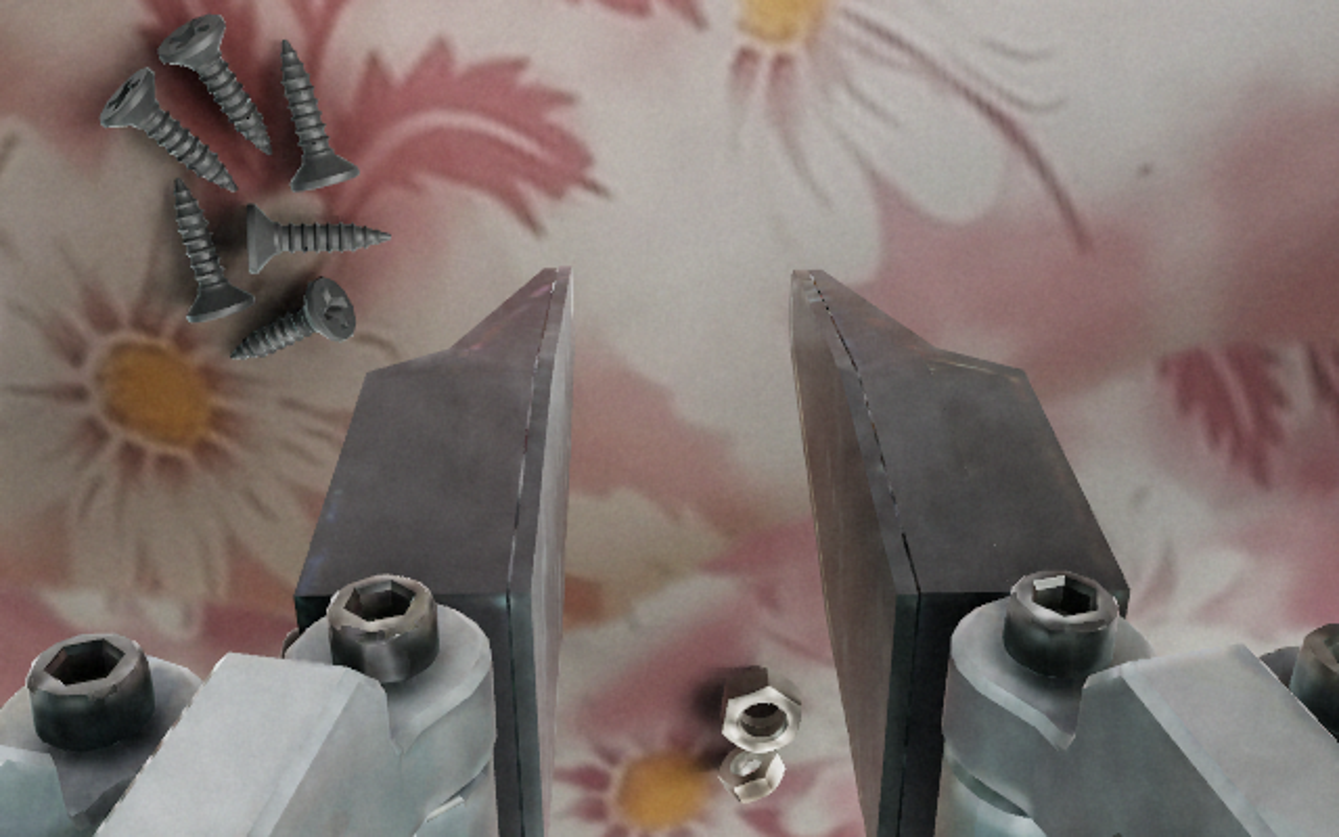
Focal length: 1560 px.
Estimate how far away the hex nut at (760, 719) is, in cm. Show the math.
Physical size ≈ 1.2 cm
Edge pixels: (760, 668), (760, 752)
Apparent size = 752 - 668 = 84 px
Distance from the camera = focal length · physical size / apparent size = 1560 · 1.2 / 84 = 22.3 cm
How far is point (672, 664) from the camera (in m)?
0.21
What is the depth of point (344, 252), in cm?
18.5
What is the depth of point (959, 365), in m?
0.11
